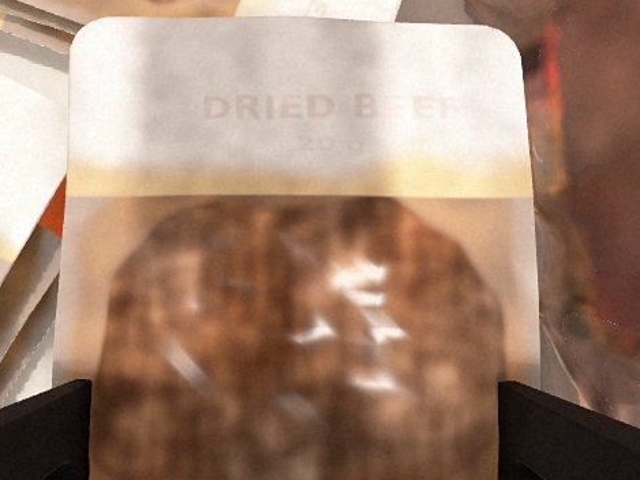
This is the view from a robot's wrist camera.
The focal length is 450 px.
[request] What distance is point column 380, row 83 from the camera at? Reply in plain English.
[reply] The depth of point column 380, row 83 is 79 mm.
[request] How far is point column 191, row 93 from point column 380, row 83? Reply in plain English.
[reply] As the crow flies, point column 191, row 93 to point column 380, row 83 is 33 mm.
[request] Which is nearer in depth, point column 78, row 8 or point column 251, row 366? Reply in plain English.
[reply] Point column 78, row 8 and point column 251, row 366 differ in depth, and the closer of them is point column 251, row 366.
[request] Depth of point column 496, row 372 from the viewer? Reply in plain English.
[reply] In camera coordinates, point column 496, row 372 has a depth of 75 mm.
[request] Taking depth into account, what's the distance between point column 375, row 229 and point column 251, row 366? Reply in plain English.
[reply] Measured point to point, point column 375, row 229 and point column 251, row 366 are 30 mm apart.
